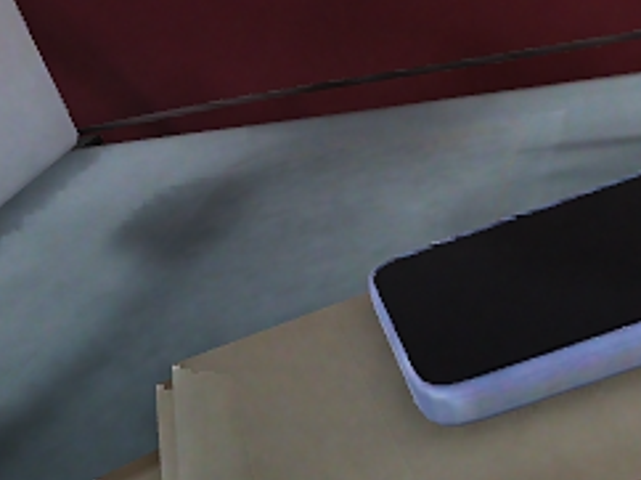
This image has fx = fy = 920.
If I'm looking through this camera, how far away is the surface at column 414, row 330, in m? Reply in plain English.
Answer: 0.237 meters or so.
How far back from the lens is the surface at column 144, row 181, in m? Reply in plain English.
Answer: 0.468 meters from the camera.
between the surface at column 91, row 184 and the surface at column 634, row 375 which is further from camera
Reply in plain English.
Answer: That's the surface at column 91, row 184.
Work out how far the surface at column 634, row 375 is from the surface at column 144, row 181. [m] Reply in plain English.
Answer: They're about 0.307 meters apart.
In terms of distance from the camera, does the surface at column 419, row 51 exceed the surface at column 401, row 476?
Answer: yes
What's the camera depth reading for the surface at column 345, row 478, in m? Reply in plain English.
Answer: Approximately 0.212 meters.
